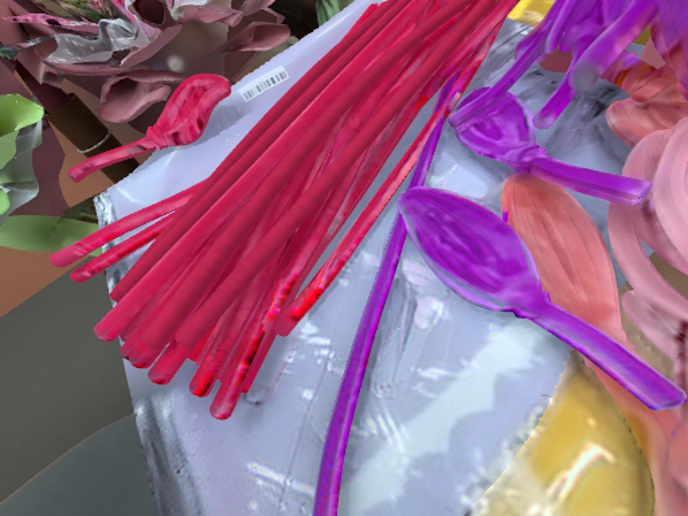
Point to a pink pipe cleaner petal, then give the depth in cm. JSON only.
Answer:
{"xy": [211, 88], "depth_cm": 21.2}

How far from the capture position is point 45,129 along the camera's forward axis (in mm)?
458

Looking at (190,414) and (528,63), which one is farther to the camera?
(528,63)

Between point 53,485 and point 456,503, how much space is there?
30.7 centimetres

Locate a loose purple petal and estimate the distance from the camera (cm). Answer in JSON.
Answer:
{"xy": [437, 219], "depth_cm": 13.7}

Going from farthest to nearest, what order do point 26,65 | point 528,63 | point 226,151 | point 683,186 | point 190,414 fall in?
point 26,65, point 226,151, point 528,63, point 190,414, point 683,186

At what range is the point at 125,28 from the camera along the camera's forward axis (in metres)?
0.447

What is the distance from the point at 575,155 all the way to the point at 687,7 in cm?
5.6

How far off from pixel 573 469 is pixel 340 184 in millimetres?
124

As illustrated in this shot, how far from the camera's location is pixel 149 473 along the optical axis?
112 millimetres

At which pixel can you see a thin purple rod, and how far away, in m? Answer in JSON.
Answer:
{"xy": [329, 479], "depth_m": 0.092}

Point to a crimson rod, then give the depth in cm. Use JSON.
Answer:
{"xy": [432, 63], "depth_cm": 16.5}

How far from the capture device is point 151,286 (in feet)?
0.379

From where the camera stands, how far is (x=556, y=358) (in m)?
0.107

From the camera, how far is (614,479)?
0.088 metres

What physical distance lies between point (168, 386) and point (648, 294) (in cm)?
16.8

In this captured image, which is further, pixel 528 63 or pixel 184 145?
pixel 184 145

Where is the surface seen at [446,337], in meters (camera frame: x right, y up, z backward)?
(0.037, -0.029, -0.116)

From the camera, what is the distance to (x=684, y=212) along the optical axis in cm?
8.3

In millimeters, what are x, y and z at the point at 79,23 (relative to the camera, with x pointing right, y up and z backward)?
(-334, 297, -412)

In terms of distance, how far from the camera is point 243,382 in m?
0.107
